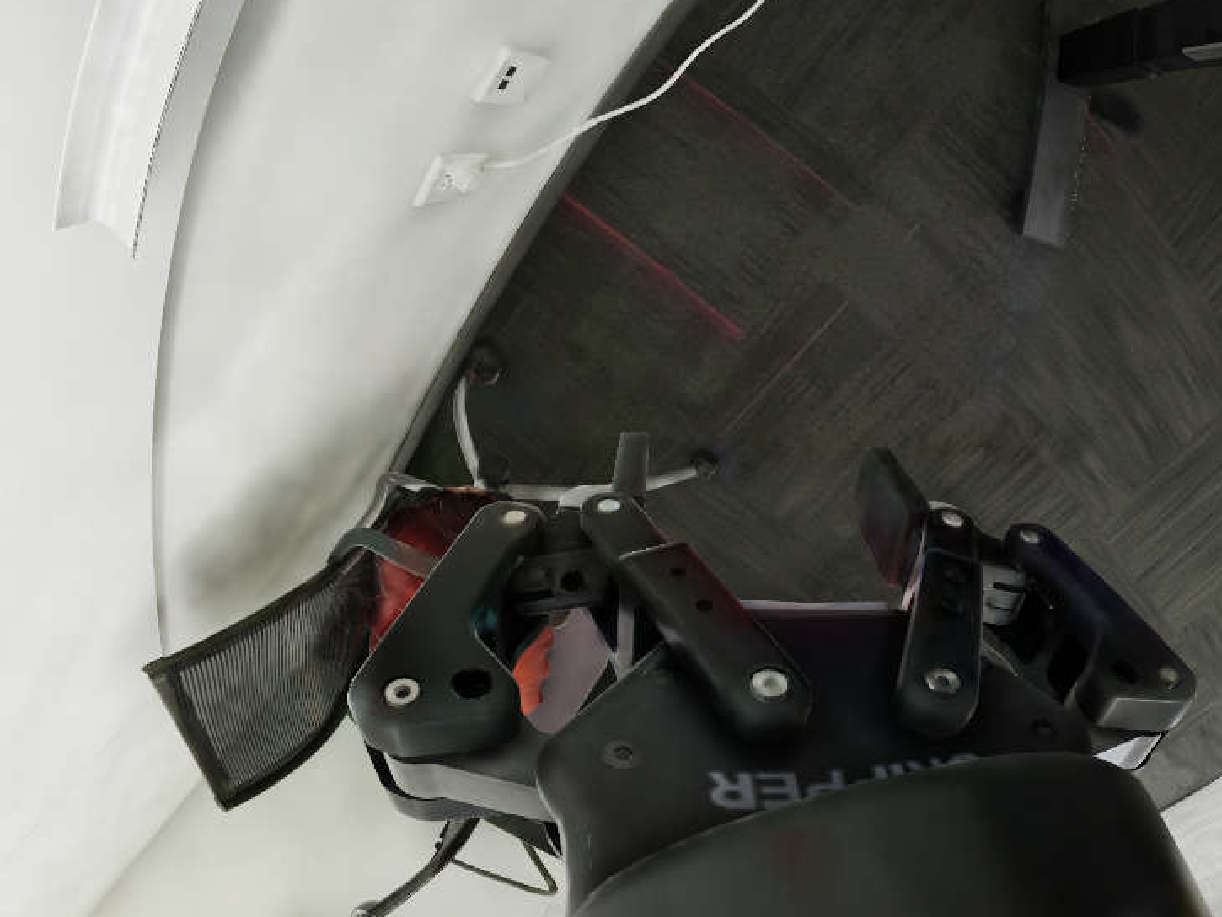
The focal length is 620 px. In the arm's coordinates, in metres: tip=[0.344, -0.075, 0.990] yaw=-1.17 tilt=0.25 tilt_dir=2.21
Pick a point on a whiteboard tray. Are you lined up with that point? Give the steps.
Whiteboard tray: pixel (140, 66)
Going straight down, the gripper lands at: (807, 204)
Error right in the image ~ -0.312 m
Error up in the image ~ 0.154 m
Image right, in the arm's axes = (cos(yaw), sin(yaw)) = (cos(-1.17), sin(-1.17)) = (0.390, -0.921)
Image up, in the arm's axes = (-sin(yaw), cos(yaw)) = (0.921, 0.390)
Move = error right * image right + error up * image up = -0.312 * (0.390, -0.921) + 0.154 * (0.921, 0.390) = (0.020, 0.347) m
Goal = tip + move = (0.344, -0.075) + (0.020, 0.347) = (0.364, 0.272) m
Length of the move = sqrt(0.020**2 + 0.347**2) = 0.348 m
Lined up (within 0.02 m)? 0.348 >= 0.02, so no
